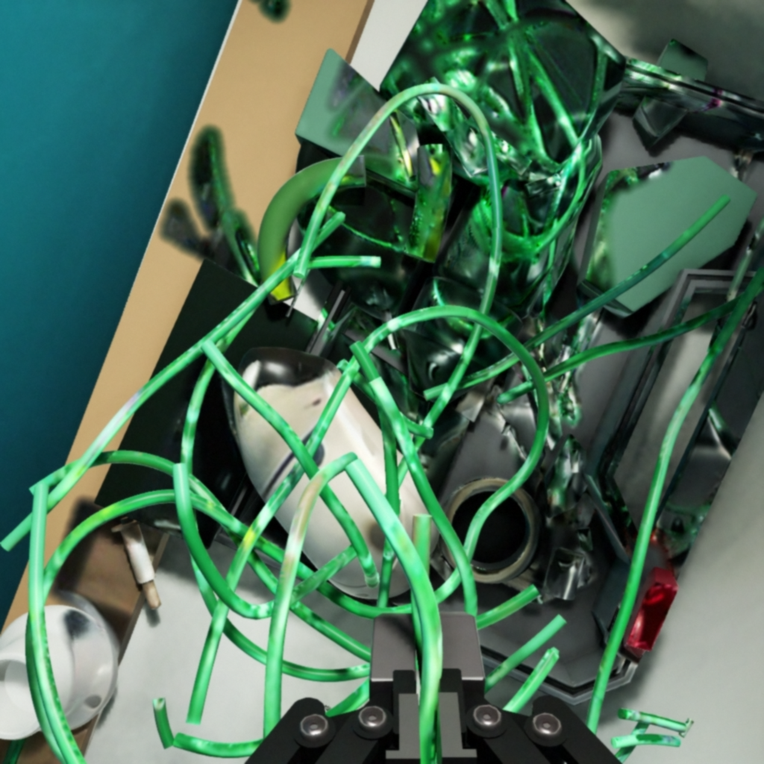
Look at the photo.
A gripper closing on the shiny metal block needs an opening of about 1.6 cm.
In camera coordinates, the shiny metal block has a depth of 42.5 cm.
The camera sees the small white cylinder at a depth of 43.3 cm.
